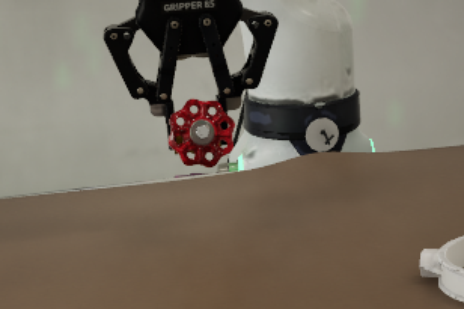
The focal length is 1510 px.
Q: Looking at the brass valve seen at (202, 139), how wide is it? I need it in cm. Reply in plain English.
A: That'd be about 4.7 cm.
